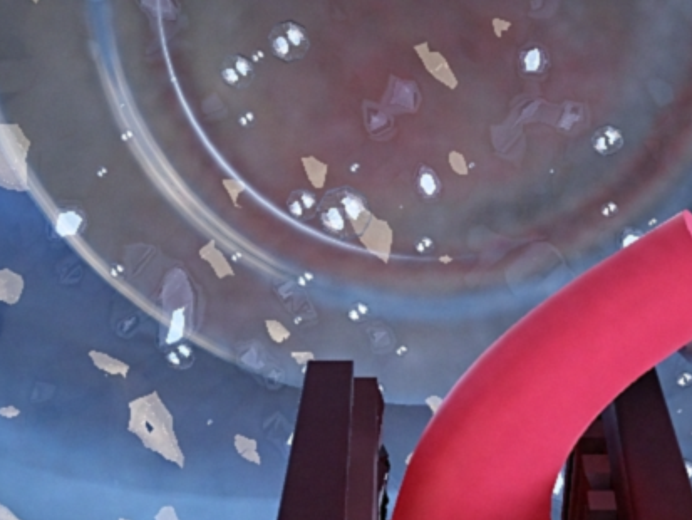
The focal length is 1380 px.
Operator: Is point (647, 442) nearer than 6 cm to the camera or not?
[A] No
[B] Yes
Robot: A
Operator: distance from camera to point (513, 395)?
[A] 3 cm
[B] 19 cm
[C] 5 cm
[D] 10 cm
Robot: D
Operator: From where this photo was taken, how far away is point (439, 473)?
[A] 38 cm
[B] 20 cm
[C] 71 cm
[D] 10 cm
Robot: D
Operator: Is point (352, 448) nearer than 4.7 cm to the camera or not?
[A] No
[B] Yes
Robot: A
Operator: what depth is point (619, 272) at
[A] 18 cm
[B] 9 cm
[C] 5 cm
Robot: B
